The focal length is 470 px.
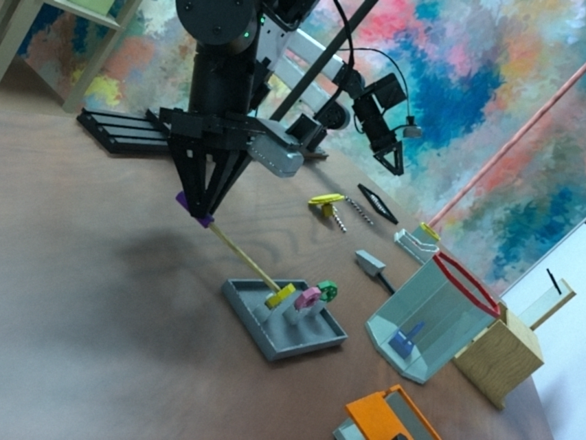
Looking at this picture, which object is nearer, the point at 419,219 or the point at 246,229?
the point at 246,229

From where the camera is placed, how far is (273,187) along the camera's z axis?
32.93 inches

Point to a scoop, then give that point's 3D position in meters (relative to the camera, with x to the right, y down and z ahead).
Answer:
[373,269], at (0.140, 0.085, 0.803)

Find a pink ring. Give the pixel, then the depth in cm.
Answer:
(314, 293), 48.3 cm

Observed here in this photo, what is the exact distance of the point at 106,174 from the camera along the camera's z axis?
49.3 centimetres

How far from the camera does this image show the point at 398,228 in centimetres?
131.9

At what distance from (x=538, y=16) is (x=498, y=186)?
0.607 meters

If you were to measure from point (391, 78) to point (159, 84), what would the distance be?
4.429ft

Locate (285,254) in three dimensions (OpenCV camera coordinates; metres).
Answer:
(-0.010, 0.047, 0.642)

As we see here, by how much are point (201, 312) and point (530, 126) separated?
156.9 cm

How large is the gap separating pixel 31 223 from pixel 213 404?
0.640 ft

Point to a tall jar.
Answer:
(419, 322)

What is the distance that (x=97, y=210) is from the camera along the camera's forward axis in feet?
1.427

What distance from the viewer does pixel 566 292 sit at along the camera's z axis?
838mm

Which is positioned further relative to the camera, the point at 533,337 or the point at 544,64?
the point at 544,64

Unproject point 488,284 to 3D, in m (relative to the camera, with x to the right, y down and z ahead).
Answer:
(0.756, 0.251, 1.769)

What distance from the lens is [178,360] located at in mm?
355

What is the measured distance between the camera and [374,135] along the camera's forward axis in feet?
3.651

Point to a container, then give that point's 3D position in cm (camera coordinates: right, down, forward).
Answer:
(407, 240), at (28.3, 5.0, 114.3)

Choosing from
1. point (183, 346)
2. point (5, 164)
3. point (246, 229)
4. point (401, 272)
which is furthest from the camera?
point (401, 272)

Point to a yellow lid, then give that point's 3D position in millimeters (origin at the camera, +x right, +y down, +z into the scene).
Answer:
(326,210), at (65, -18, 890)

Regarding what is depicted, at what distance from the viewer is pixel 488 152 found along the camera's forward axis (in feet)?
5.611
